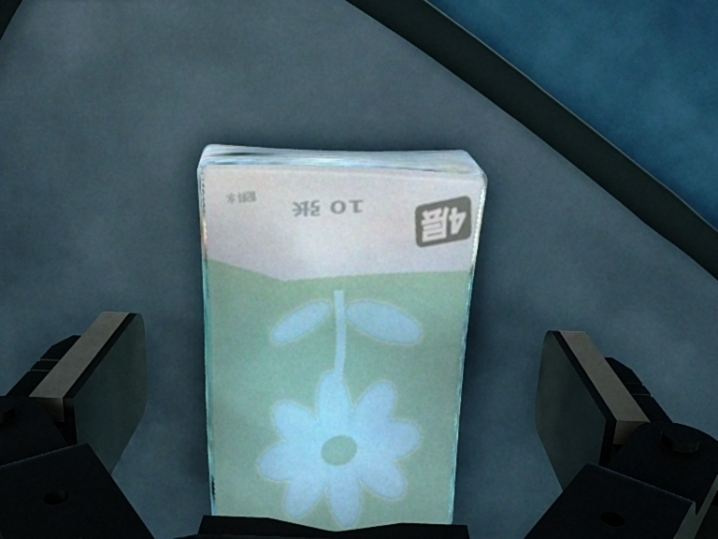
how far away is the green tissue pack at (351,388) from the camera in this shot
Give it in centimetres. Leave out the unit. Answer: 15.0
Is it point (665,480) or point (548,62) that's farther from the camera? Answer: point (548,62)
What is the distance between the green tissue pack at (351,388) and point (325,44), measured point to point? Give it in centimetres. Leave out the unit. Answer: 6.8
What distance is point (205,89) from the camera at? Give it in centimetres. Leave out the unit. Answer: 15.0
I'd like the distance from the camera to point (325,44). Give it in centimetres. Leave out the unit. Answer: 14.8
